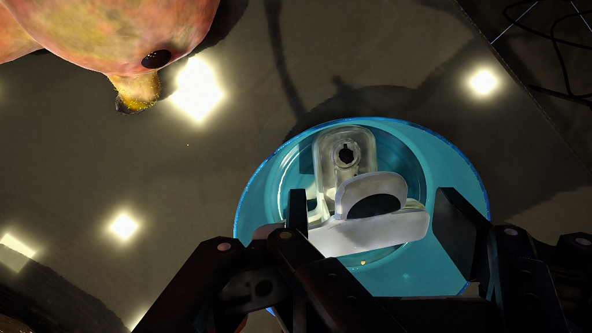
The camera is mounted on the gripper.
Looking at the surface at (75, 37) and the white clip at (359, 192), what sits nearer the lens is the surface at (75, 37).
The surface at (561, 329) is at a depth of 75 millimetres.
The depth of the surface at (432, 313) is 90 millimetres.
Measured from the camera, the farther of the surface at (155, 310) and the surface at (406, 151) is the surface at (406, 151).
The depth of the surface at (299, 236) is 117 millimetres.
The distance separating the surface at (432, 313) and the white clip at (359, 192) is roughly 75 millimetres.
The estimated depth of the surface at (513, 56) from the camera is 1085 millimetres.
